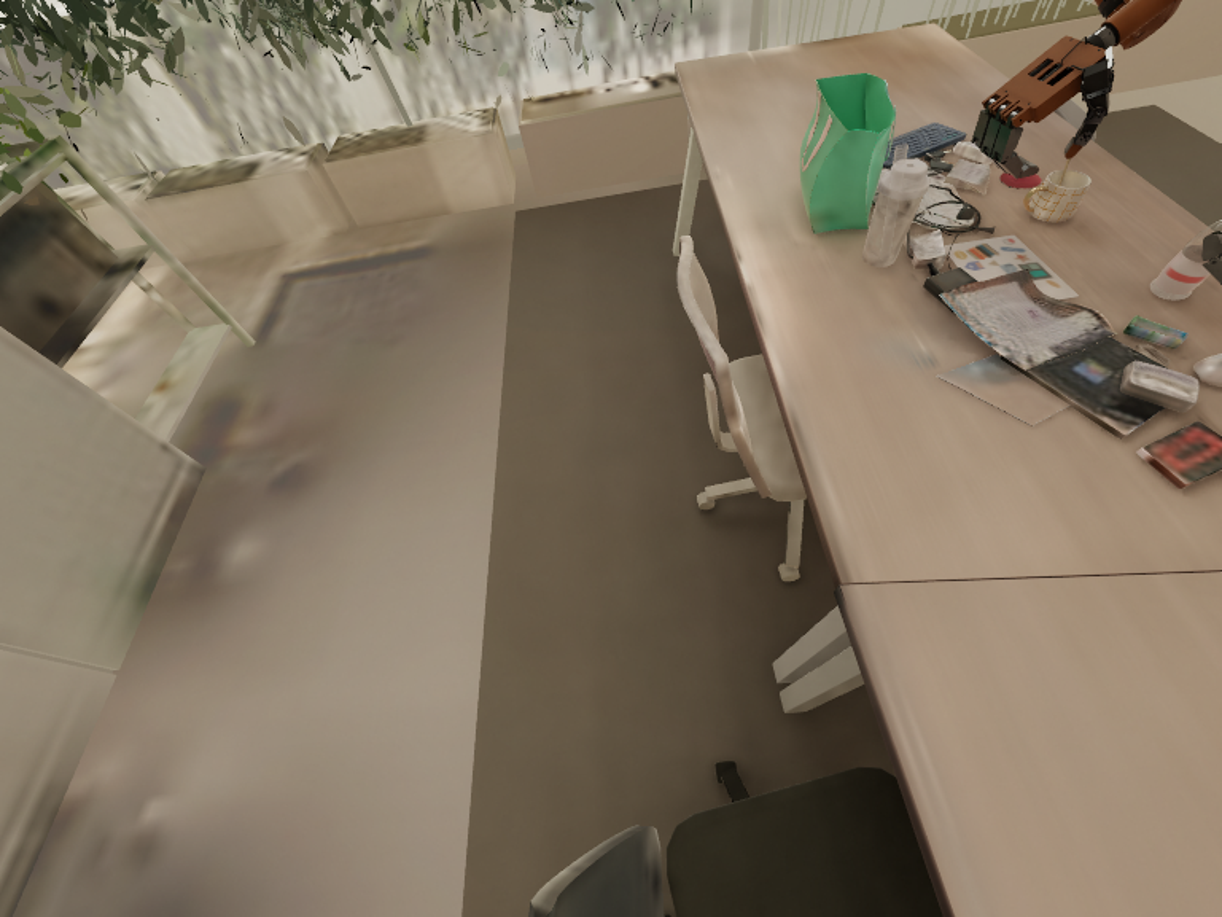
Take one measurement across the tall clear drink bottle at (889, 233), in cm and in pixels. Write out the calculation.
Actual size ~ 15.1 cm
Edge pixels: (880, 267), (899, 199)
Size in the image = sqrt((899 - 880)**2 + (267 - 199)**2) = 71 px
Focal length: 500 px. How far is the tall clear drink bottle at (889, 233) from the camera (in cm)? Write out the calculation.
Depth = focal length * actual size / size in the image = 500 * 15.1 / 71 = 106.3 cm
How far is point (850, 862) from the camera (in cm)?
79.4
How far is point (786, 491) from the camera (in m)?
1.189
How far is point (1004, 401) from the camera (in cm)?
89.5
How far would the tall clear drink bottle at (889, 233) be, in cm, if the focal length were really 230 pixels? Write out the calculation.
Depth = focal length * actual size / size in the image = 230 * 15.1 / 71 = 48.9 cm
